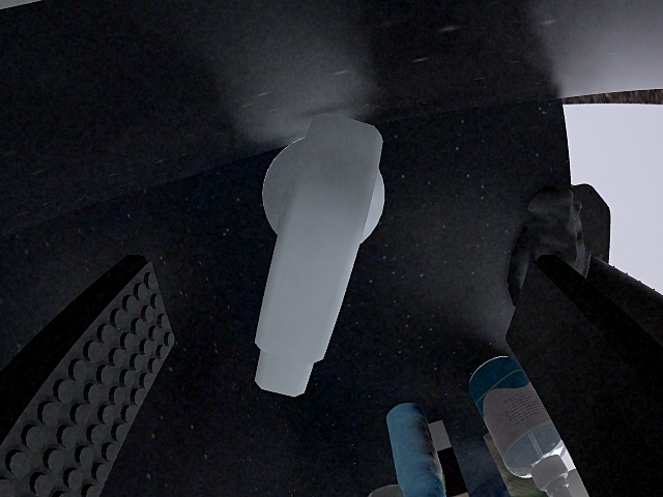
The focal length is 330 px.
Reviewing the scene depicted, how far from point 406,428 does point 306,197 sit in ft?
0.999

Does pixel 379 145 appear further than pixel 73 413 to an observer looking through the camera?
Yes

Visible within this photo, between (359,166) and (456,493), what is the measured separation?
33.1 centimetres

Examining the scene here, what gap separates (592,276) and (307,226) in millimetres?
831

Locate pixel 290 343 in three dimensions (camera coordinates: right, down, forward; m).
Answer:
(-0.012, 0.027, 0.090)

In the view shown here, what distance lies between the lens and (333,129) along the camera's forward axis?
8.4 centimetres

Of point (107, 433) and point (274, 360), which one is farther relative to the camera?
point (274, 360)

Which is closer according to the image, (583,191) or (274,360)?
(274,360)

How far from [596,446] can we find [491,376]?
310 millimetres

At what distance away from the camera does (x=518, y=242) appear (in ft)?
0.891

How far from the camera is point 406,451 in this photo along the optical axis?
26.7cm

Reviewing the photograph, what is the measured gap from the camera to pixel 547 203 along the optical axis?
255mm

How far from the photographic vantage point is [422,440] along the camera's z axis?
27.5 centimetres

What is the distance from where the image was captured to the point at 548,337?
48 millimetres

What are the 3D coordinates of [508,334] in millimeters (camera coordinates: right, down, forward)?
(39, 19, 62)

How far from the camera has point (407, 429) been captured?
29.3 cm

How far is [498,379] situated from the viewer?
283 millimetres
